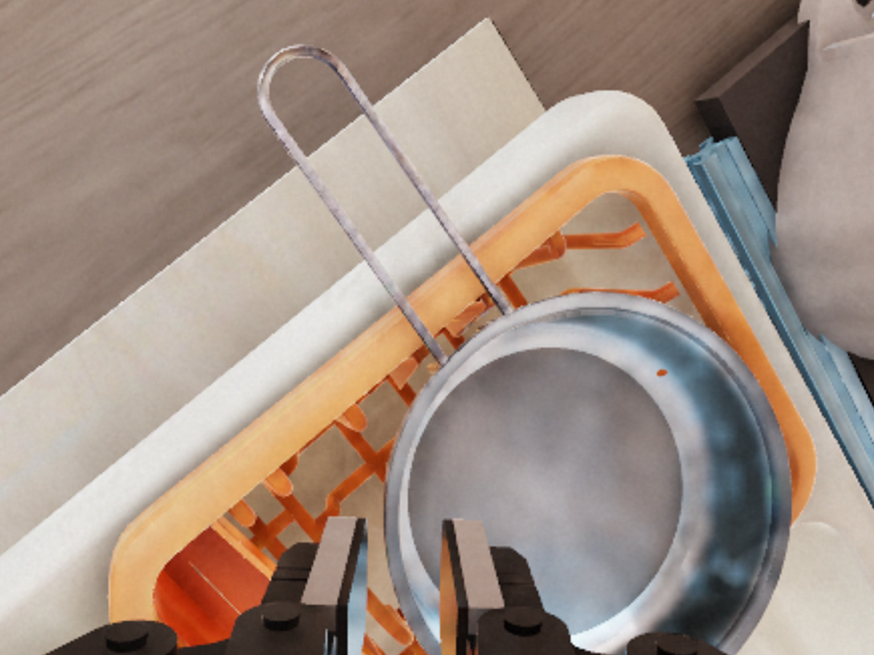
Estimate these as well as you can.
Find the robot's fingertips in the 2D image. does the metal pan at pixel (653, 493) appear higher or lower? higher
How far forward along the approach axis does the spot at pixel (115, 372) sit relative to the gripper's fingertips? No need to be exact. 5in
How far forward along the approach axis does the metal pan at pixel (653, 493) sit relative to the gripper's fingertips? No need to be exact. 3in
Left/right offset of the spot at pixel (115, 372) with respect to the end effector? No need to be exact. left by 4in
